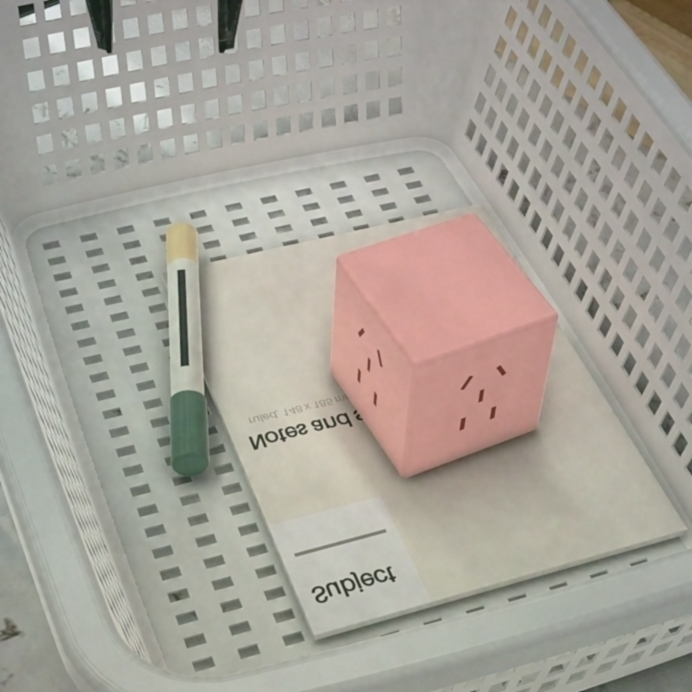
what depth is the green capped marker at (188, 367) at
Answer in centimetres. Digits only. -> 63.0
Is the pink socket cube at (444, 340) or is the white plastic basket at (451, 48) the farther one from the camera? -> white plastic basket
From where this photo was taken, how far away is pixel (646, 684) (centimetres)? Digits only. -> 56.5
